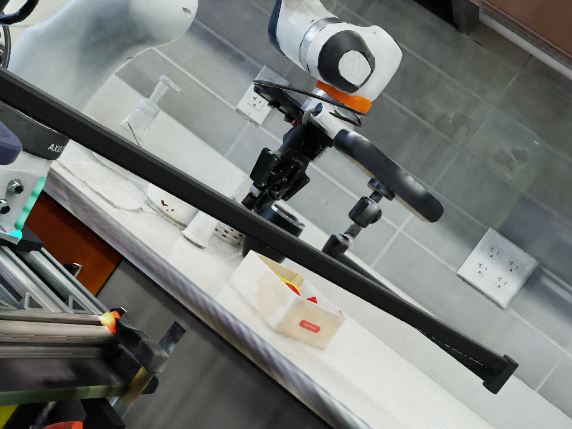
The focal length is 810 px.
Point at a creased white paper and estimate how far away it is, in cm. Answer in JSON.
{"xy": [99, 177], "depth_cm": 130.0}
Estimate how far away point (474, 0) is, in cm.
135.2
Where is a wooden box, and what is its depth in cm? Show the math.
Position in the image: (315, 330)
Opposite edges: (237, 266), (333, 336)
Span in the image = √((333 - 237)² + (336 - 266)²) = 119 px
True span ≈ 18.5 cm
Depth = focal length × true span / span in the image = 810 × 18.5 / 119 = 125.9 cm
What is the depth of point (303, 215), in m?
1.740
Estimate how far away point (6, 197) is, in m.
0.960
